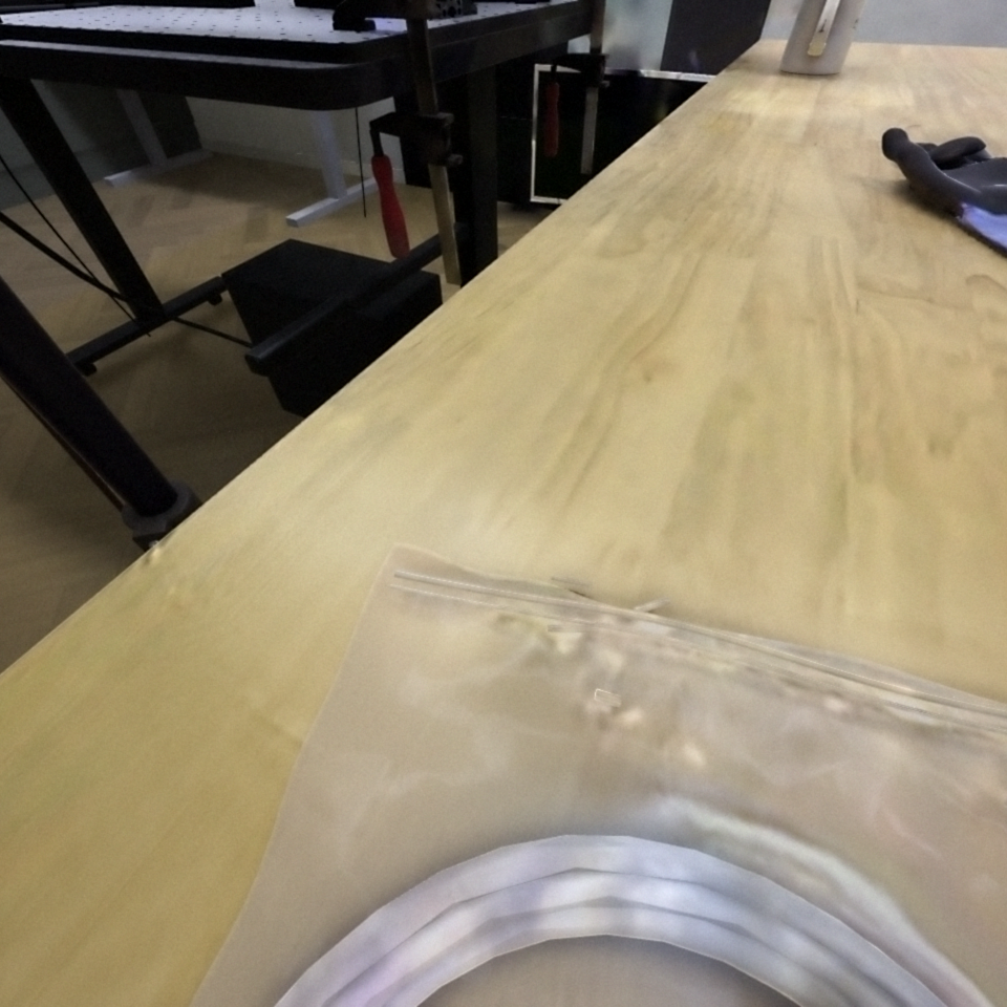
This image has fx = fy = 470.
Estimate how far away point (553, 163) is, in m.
1.886
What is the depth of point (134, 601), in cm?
13.1
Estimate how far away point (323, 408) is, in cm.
18.6
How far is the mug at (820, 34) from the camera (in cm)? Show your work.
True span ≈ 8.2 cm
Endpoints: (793, 25), (850, 45)
Span in pixels = √((850 − 793)² + (45 − 25)²) = 60 px
Distance from the camera = focal length × true span ÷ span in pixels = 470 × 8.2 ÷ 60 = 64.2 cm
